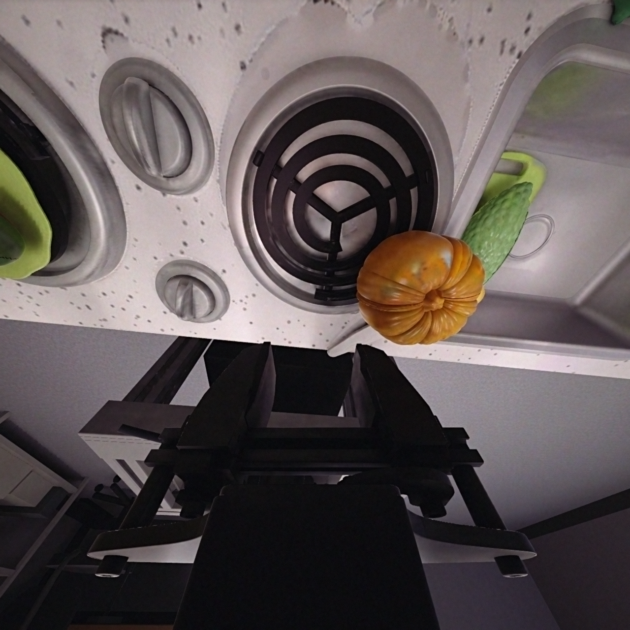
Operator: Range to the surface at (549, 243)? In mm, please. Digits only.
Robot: 202
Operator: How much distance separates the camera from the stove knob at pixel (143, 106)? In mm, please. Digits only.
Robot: 92
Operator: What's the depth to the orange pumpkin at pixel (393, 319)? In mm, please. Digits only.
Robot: 98
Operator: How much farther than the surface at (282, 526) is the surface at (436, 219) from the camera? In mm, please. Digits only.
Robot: 93
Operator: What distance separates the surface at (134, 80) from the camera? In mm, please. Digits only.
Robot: 88
